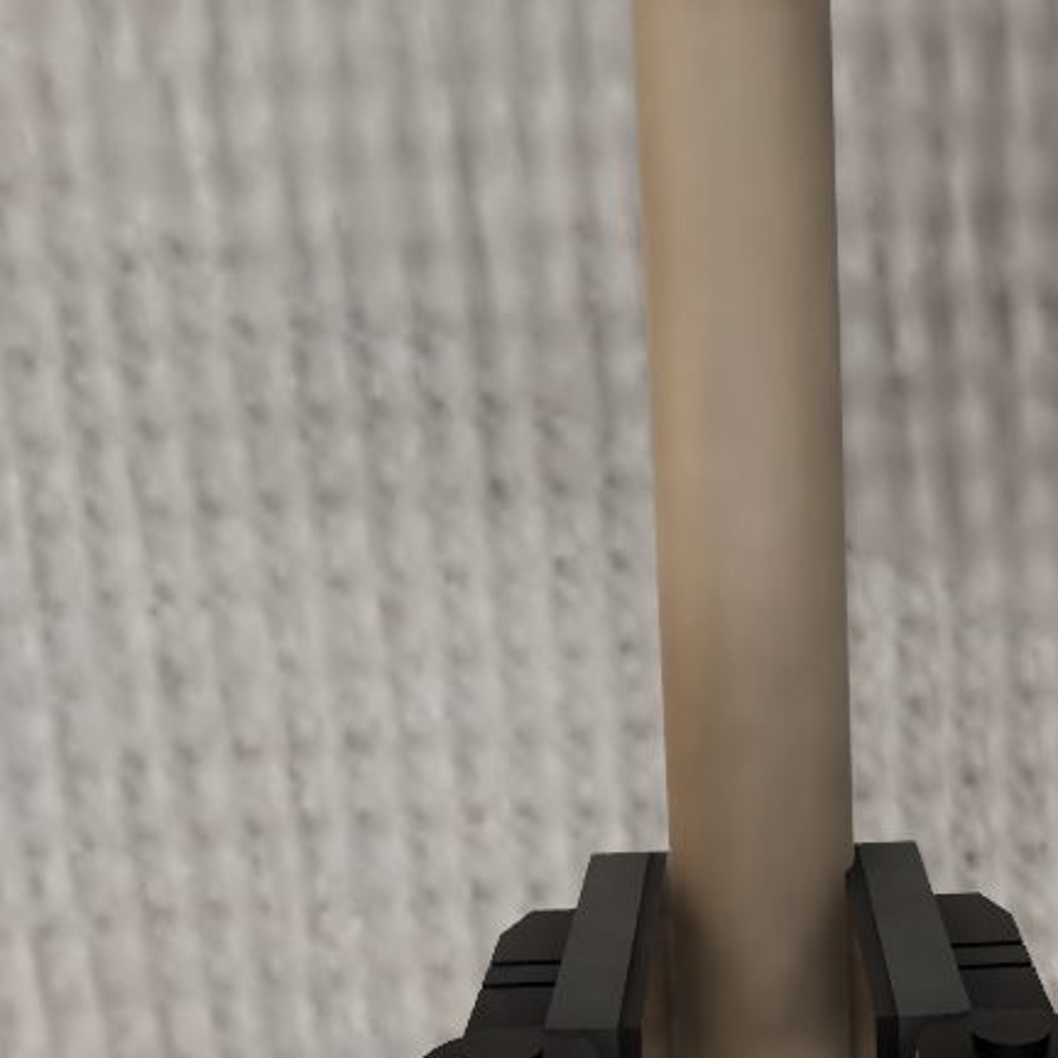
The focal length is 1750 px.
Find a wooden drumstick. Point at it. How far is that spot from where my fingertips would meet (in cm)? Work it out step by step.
Where the fingertips would meet: at (759, 985), depth ≈ 14.9 cm
Wooden drumstick: at (755, 427), depth ≈ 13.4 cm
Forward = object depth − fingertip depth = 13.4 − 14.9 = -1.5 cm
Right of the fingertips ≈ 0.0 cm
Down from the fingertips ≈ -4.7 cm
Straight-line distance = √(forward² + right² + down²) = √((-1.5)² + 0.0² + (-4.7)²) = 4.9 cm
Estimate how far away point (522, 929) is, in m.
0.145
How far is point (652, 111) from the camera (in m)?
0.133
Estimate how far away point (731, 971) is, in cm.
14.2
